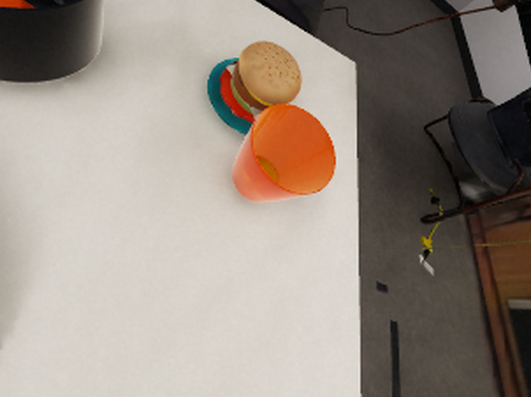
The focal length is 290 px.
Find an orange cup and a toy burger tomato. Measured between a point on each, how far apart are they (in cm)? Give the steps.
Orange cup: at (294, 162), depth ~ 28.4 cm
Toy burger tomato: at (227, 86), depth ~ 28.6 cm
Gap across the image ~ 10.1 cm
Depth gap = 28.6 - 28.4 = 0.2 cm
Distance = sqrt(gap across the image**2 + depth gap**2) = sqrt(10.1**2 + 0.2**2) = 10.1 cm
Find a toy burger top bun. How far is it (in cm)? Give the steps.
Location: (276, 69)
Edge pixels: (246, 48), (295, 97)
Size in the image = sqrt((295 - 246)**2 + (97 - 48)**2) = 69 px
Physical size ~ 6.3 cm
Distance = focal length * physical size / size in the image = 290 * 6.3 / 69 = 26.5 cm
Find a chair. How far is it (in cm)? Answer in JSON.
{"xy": [505, 158], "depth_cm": 150.9}
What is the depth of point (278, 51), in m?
0.275
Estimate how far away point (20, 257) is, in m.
0.177
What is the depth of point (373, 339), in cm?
118.6
